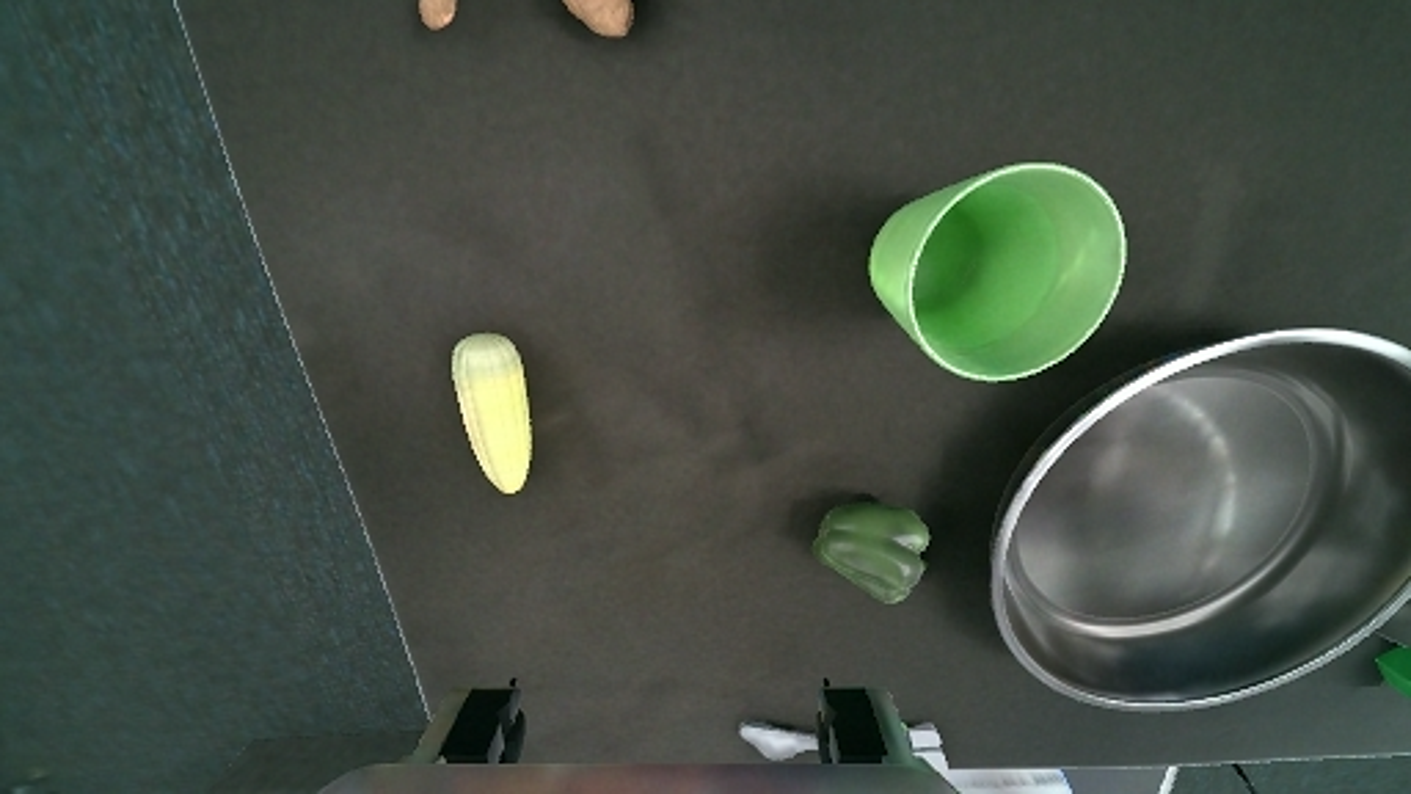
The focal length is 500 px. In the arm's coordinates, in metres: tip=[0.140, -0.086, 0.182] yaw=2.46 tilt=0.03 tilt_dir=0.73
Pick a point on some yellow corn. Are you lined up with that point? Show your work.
Yellow corn: at (491, 362)
Where the gripper would land: (692, 412)
Offset right in the picture ≈ -0.097 m
Offset up in the picture ≈ 0.039 m
Picture right, in the arm's axes = (cos(yaw), sin(yaw)) = (cos(2.46), sin(2.46)) = (-0.777, 0.630)
Picture up, in the arm's axes = (-sin(yaw), cos(yaw)) = (-0.630, -0.777)
Move = offset right * picture right + offset up * picture up = -0.097 * (-0.777, 0.630) + 0.039 * (-0.630, -0.777) = (0.051, -0.091) m
New position = tip + move = (0.140, -0.086) + (0.051, -0.091) = (0.191, -0.177) m
Distance to move = sqrt(0.051^2 + (-0.091)^2) = 0.104 m
Lined up (within 0.02 m)? 0.104 >= 0.02, so no
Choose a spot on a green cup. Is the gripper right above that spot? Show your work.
Green cup: at (938, 268)
Where the gripper would land: (692, 412)
Offset right in the picture ≈ 0.124 m
Offset up in the picture ≈ 0.080 m
Picture right, in the arm's axes = (cos(yaw), sin(yaw)) = (cos(2.46), sin(2.46)) = (-0.777, 0.630)
Picture up, in the arm's axes = (-sin(yaw), cos(yaw)) = (-0.630, -0.777)
Move = offset right * picture right + offset up * picture up = 0.124 * (-0.777, 0.630) + 0.080 * (-0.630, -0.777) = (-0.147, 0.016) m
New position = tip + move = (0.140, -0.086) + (-0.147, 0.016) = (-0.007, -0.070) m
Distance to move = sqrt((-0.147)^2 + 0.016^2) = 0.148 m
Lined up (within 0.02 m)? 0.148 >= 0.02, so no
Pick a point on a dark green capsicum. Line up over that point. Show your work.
Dark green capsicum: at (883, 552)
Where the gripper would land: (692, 412)
Offset right in the picture ≈ 0.101 m
Offset up in the picture ≈ -0.061 m
Picture right, in the arm's axes = (cos(yaw), sin(yaw)) = (cos(2.46), sin(2.46)) = (-0.777, 0.630)
Picture up, in the arm's axes = (-sin(yaw), cos(yaw)) = (-0.630, -0.777)
Move = offset right * picture right + offset up * picture up = 0.101 * (-0.777, 0.630) + (-0.061) * (-0.630, -0.777) = (-0.040, 0.111) m
New position = tip + move = (0.140, -0.086) + (-0.040, 0.111) = (0.100, 0.025) m
Distance to move = sqrt((-0.040)^2 + 0.111^2) = 0.118 m
Lined up to begin with (within 0.02 m)? 0.118 >= 0.02, so no
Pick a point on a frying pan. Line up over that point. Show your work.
Frying pan: at (1136, 555)
Where the gripper would land: (692, 412)
Offset right in the picture ≈ 0.275 m
Offset up in the picture ≈ -0.093 m
Picture right, in the arm's axes = (cos(yaw), sin(yaw)) = (cos(2.46), sin(2.46)) = (-0.777, 0.630)
Picture up, in the arm's axes = (-sin(yaw), cos(yaw)) = (-0.630, -0.777)
Move = offset right * picture right + offset up * picture up = 0.275 * (-0.777, 0.630) + (-0.093) * (-0.630, -0.777) = (-0.155, 0.246) m
New position = tip + move = (0.140, -0.086) + (-0.155, 0.246) = (-0.015, 0.160) m
Distance to move = sqrt((-0.155)^2 + 0.246^2) = 0.291 m
Lined up to begin with (within 0.02 m)? 0.291 >= 0.02, so no
